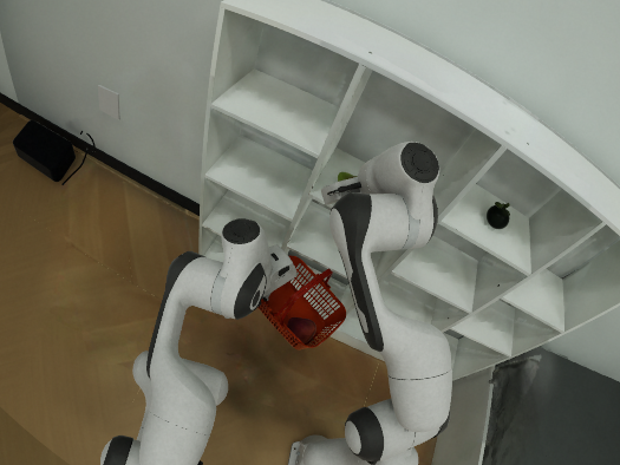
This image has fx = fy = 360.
Q1. What's the as-the-crow-flies distance from the black box near (49,146) to the red plastic basket near (293,300)?
A1. Roughly 1.433 m

Q2. Could you figure out which of the black box near (49,146) and the red plastic basket near (293,300) is farther away?
A2. The black box

Q3. Which is nearer in depth, the spot at (102,238) or the dark round plant near (496,221)?
A3. The dark round plant near (496,221)

Q4. How long would a straight line from the dark round plant near (496,221) to the spot at (102,238) be?
A4. Roughly 1.412 m

Q5. Which sits closer to the camera, the spot at (497,93) or the spot at (216,209), in this frame?
A5. The spot at (497,93)

Q6. Verify: the spot at (496,83) has smaller depth from the camera than the spot at (511,417).
A6. Yes

Q7. Depth of the spot at (561,394) from the viewer?
A7. Roughly 1.113 m

Q8. Tell me the distance between the camera and the spot at (585,446).
A8. Roughly 0.996 m

